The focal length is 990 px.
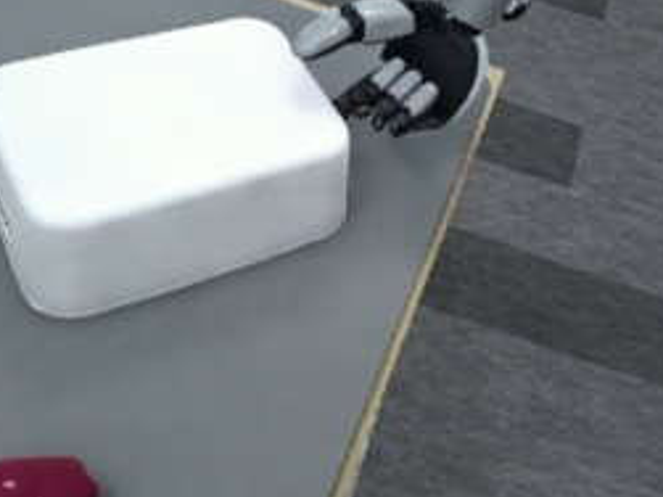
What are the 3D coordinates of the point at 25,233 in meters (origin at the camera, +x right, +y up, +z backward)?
(-0.219, 0.011, -0.728)

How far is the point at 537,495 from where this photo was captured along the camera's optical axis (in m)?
1.606

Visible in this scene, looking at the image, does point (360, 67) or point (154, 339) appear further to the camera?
point (360, 67)

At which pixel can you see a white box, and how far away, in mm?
[231, 125], 789 mm

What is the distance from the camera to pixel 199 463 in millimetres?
712

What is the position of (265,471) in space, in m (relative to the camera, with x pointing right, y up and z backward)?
(-0.046, -0.157, -0.715)

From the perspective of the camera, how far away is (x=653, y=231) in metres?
2.015

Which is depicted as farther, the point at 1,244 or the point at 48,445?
the point at 1,244

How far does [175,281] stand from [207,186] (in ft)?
0.299

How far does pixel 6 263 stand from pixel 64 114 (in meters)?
0.126

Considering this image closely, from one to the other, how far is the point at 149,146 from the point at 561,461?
3.670ft

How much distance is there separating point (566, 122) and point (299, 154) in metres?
1.527

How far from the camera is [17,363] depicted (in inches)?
29.18

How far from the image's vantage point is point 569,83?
2.277 metres

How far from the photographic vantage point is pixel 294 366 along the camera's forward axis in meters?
0.772

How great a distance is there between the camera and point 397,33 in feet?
2.696

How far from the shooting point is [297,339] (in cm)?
78.7
